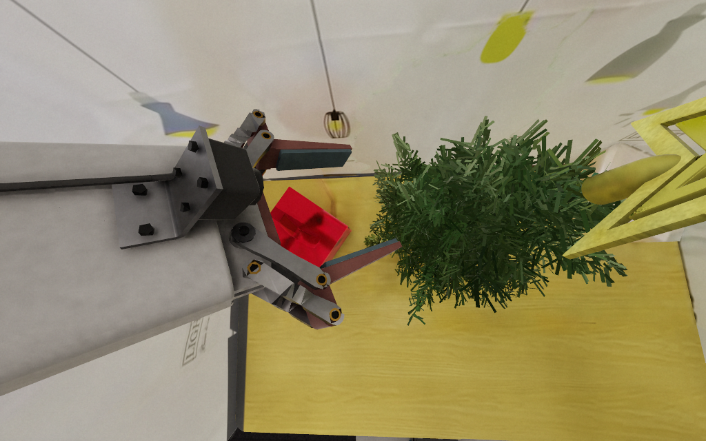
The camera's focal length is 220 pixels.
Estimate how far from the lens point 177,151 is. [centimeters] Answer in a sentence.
The depth is 10.7 cm.
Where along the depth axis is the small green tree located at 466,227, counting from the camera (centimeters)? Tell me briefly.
About 23.5 cm from the camera.
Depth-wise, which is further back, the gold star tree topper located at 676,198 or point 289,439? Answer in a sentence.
My answer is point 289,439.
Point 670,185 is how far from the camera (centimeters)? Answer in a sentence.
The depth is 9.4 cm.
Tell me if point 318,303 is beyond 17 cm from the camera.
no
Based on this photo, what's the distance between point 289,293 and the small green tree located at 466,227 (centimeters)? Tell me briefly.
Estimated: 20.1 cm.
